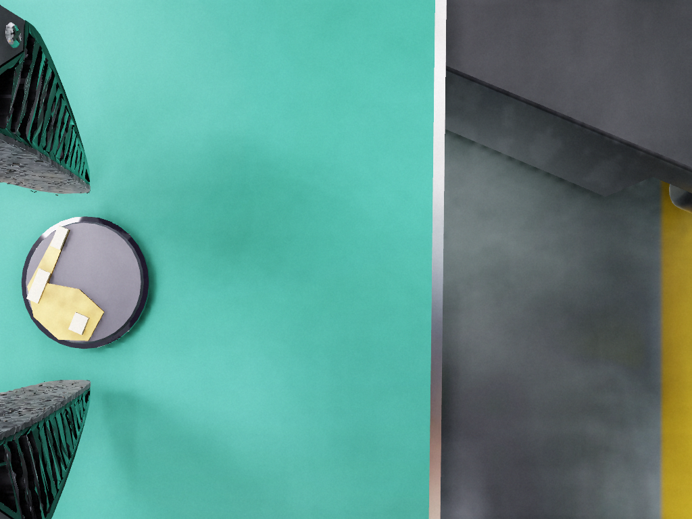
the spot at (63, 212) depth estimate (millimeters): 204
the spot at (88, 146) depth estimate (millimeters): 204
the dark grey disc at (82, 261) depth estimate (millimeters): 199
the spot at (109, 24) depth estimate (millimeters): 204
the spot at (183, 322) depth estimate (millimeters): 200
